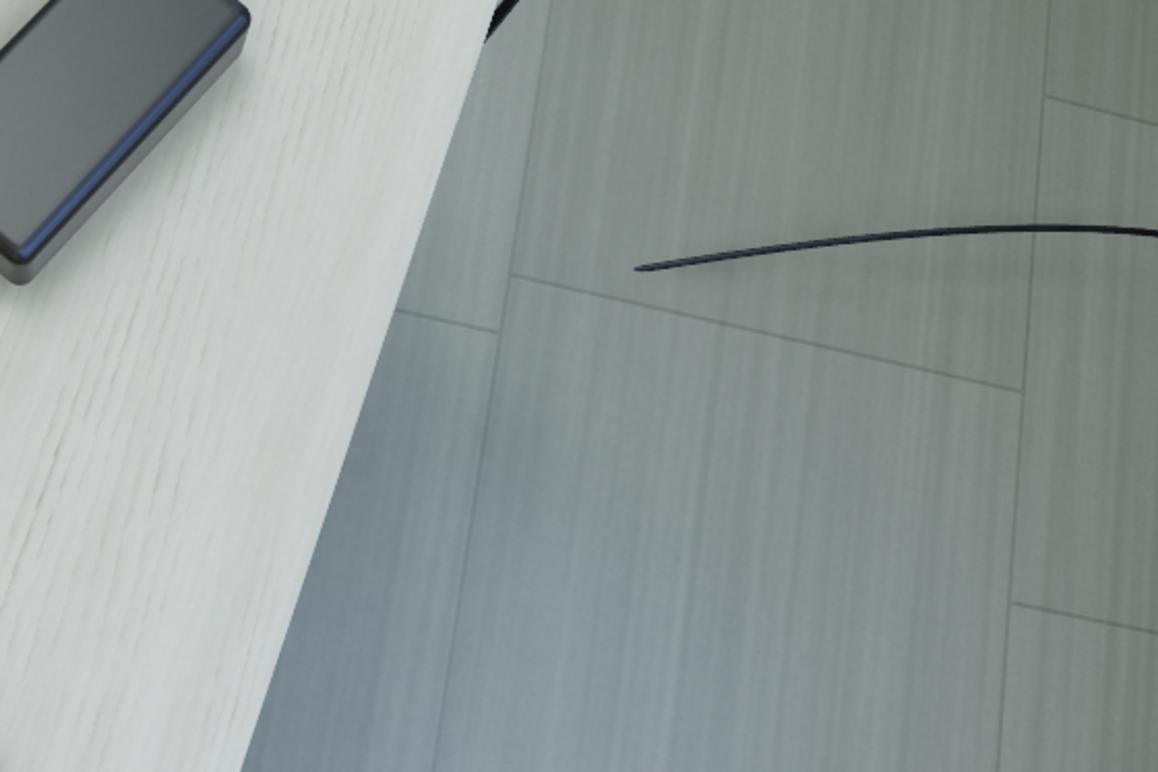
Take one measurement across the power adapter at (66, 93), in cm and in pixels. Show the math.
Real span ≈ 5.3 cm
Opposite edges: (8, 39), (140, 161)
Span in the image = √((140 − 8)² + (161 − 39)²) = 180 px
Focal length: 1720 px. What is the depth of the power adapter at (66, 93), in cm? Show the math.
Distance = focal length × real span ÷ span in the image = 1720 × 5.3 ÷ 180 = 50.6 cm
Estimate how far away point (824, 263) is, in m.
1.42
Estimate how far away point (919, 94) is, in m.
1.48
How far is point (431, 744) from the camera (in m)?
1.26
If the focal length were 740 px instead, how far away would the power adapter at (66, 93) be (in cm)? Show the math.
Distance = focal length × real span ÷ span in the image = 740 × 5.3 ÷ 180 = 21.8 cm
